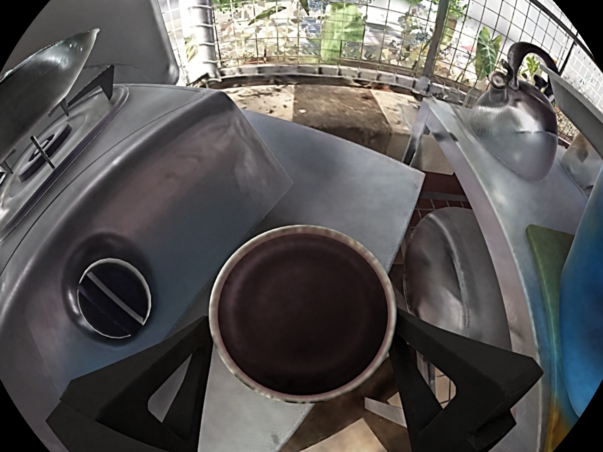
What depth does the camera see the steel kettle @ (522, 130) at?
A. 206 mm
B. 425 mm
A. 206 mm
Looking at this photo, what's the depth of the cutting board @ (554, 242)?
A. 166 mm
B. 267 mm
A. 166 mm
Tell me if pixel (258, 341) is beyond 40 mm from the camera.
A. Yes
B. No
A. Yes
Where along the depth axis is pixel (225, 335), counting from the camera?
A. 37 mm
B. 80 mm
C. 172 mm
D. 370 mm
B. 80 mm
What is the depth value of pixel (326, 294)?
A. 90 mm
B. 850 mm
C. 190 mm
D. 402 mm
A. 90 mm
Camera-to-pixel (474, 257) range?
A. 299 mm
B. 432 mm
A. 299 mm
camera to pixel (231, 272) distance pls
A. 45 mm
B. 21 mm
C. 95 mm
C. 95 mm
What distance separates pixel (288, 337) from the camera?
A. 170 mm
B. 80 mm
B. 80 mm
